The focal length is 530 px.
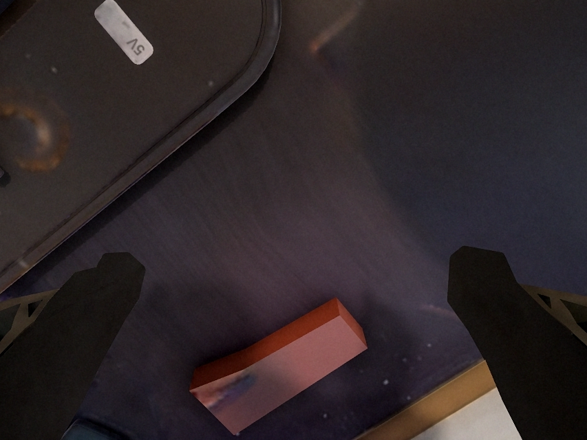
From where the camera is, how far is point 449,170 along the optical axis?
0.198 metres

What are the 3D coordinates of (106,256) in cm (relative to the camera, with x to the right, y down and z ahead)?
(-3.9, 0.8, 10.9)

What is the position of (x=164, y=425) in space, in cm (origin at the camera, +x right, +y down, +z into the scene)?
(-5.7, 9.2, 23.4)

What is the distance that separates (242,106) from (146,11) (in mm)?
46

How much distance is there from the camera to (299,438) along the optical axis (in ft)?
0.780

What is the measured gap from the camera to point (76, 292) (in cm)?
9.8

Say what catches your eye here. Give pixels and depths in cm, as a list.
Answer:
- red-orange block [242,378]: 20.9 cm

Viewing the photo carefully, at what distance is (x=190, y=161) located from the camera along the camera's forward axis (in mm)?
195

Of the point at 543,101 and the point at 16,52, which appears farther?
the point at 543,101

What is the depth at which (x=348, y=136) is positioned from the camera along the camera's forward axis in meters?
0.193

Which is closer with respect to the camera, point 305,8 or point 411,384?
point 305,8

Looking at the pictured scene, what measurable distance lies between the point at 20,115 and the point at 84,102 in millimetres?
21

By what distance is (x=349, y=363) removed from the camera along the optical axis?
225mm

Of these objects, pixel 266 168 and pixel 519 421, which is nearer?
pixel 519 421

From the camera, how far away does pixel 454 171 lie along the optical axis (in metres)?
0.199

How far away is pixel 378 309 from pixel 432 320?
24mm

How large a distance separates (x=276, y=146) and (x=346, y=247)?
0.049m

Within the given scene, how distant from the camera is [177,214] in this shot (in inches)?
7.96
